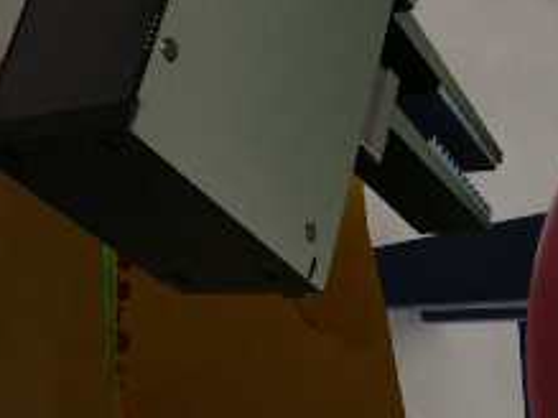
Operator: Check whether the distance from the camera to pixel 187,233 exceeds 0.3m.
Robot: Nope
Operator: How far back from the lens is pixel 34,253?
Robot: 0.39m
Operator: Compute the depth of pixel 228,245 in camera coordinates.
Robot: 0.22m
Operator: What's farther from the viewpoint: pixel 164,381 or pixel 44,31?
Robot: Pixel 164,381
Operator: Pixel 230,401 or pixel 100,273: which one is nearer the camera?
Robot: Pixel 100,273
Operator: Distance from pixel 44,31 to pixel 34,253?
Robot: 0.19m
